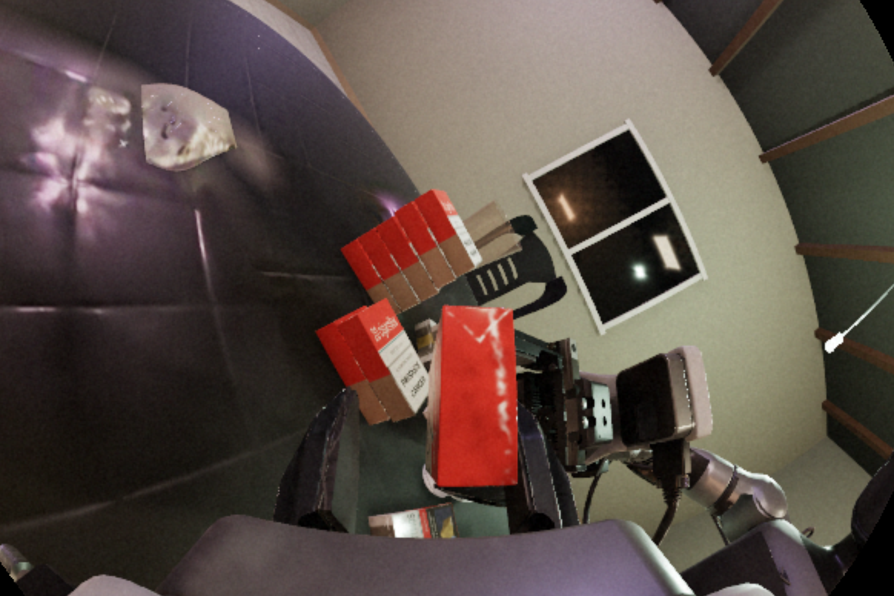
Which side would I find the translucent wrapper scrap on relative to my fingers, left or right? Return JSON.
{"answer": "left"}
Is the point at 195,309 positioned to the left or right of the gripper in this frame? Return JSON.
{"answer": "left"}
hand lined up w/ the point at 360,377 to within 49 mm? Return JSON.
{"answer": false}
